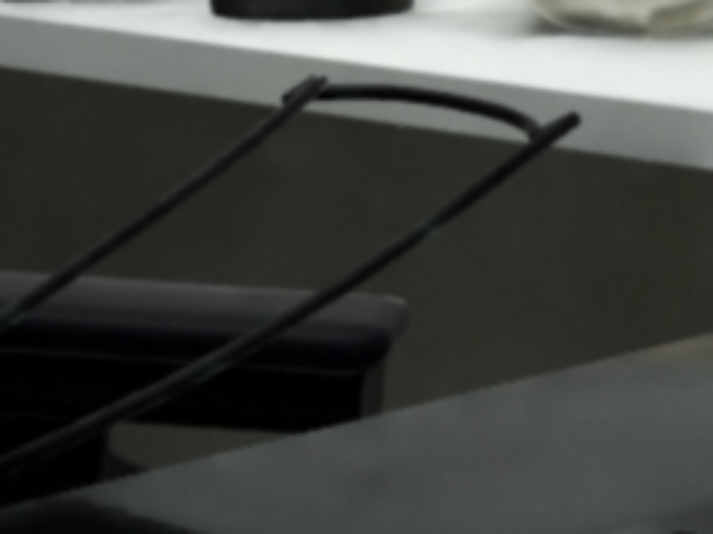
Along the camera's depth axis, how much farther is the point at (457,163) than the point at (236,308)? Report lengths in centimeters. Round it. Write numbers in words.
one hundred twenty centimetres

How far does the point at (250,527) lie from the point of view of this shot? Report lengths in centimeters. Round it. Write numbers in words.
ninety-eight centimetres

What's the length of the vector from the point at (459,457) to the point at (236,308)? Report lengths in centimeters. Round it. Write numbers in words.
fifty-seven centimetres

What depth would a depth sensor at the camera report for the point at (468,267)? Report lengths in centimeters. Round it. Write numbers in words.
two hundred eighty-two centimetres

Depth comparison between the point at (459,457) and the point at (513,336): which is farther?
the point at (513,336)

